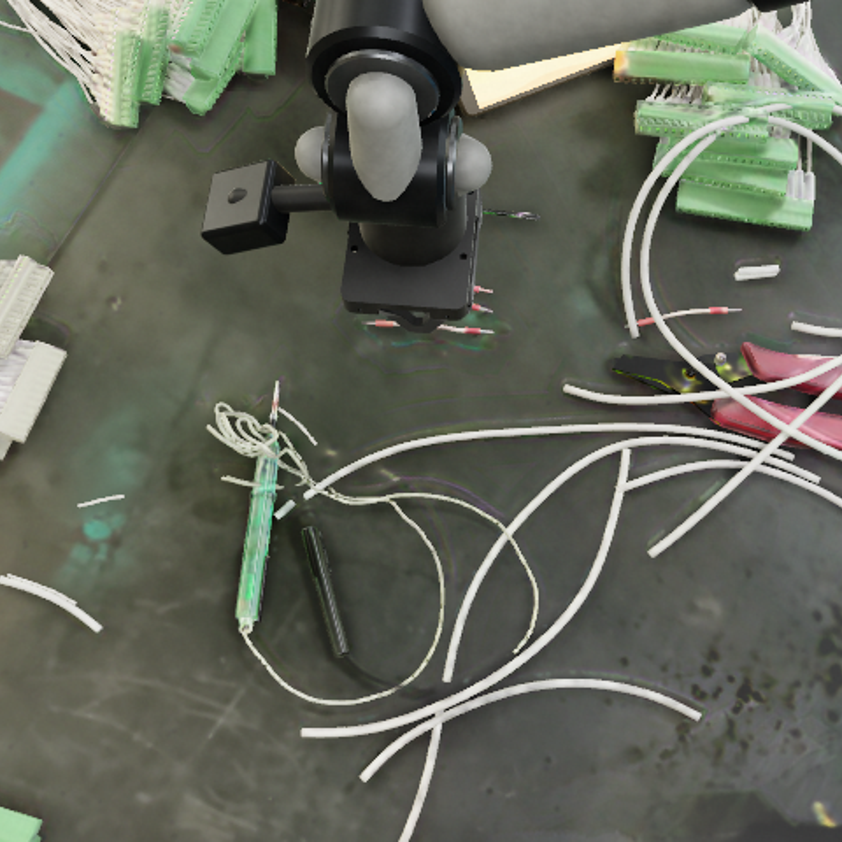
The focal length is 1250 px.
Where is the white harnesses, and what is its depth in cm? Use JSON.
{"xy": [114, 37], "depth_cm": 81.7}
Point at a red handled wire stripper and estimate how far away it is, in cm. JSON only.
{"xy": [723, 363], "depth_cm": 76.9}
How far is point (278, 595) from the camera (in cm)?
71.4
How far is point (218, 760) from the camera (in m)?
0.68
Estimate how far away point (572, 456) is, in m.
0.75
